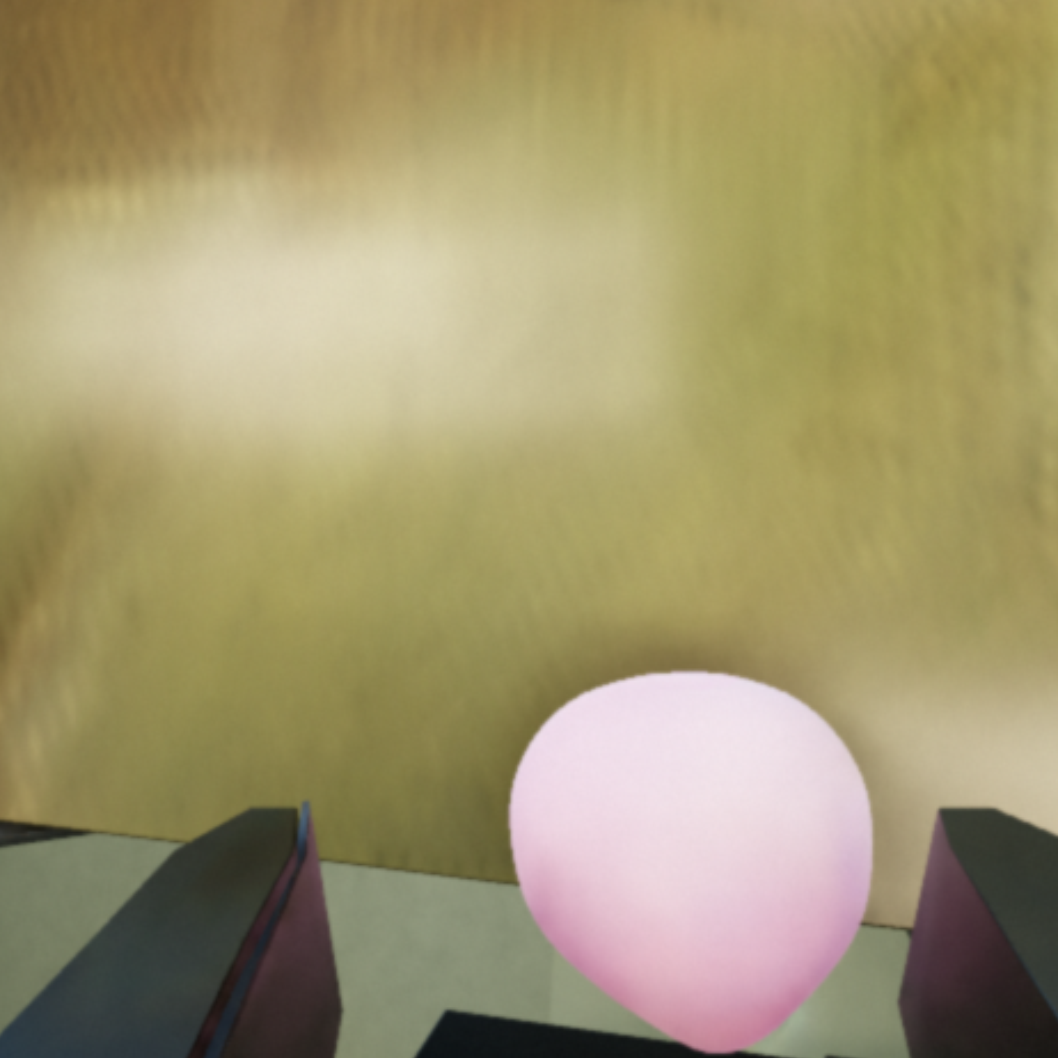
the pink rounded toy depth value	8.2 cm
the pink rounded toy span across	3.8 cm
